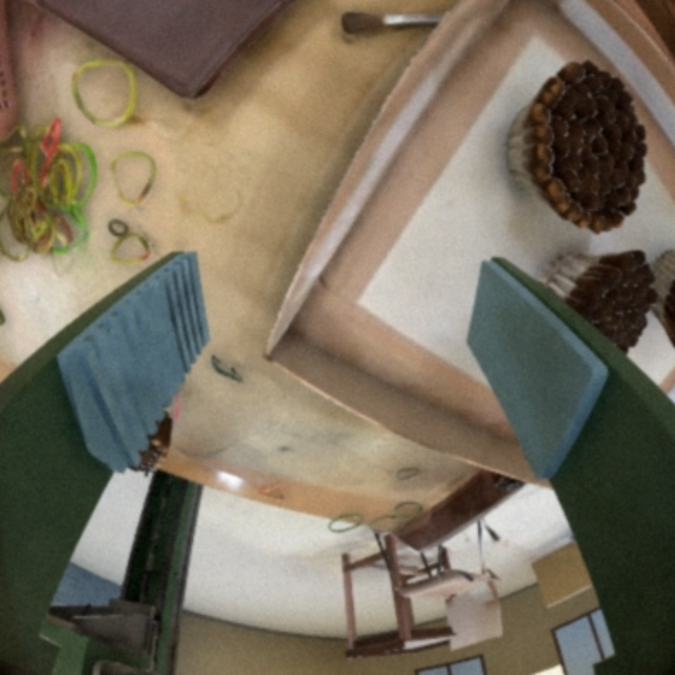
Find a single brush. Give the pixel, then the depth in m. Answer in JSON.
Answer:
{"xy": [368, 21], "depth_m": 0.110}

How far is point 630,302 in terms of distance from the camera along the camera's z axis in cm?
12.1

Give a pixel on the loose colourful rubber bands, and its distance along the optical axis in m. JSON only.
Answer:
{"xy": [21, 216], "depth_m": 0.141}

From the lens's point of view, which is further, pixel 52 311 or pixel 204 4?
pixel 52 311

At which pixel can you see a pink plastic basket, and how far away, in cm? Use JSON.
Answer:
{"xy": [7, 113], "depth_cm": 9.8}

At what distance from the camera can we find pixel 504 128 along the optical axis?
0.14 metres

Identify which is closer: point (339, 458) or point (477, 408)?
point (477, 408)

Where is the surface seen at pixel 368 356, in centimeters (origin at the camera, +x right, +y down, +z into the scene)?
(1.8, 1.1, 20.5)

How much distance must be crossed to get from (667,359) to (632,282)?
6.45 inches

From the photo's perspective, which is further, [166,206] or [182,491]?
[182,491]

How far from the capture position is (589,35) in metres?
0.10

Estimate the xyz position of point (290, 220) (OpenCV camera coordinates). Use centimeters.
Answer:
(-2.4, -6.0, 17.0)

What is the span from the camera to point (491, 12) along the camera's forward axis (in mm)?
100

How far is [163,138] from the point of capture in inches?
5.44

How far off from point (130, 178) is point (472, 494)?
15.21 inches

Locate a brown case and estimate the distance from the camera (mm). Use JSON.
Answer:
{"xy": [187, 6], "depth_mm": 88}

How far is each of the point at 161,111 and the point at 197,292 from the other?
0.409ft

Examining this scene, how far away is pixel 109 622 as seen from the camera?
0.39m

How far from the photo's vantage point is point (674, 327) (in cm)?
12.6

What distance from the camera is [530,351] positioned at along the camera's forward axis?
2.12 inches

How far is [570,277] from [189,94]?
0.20m
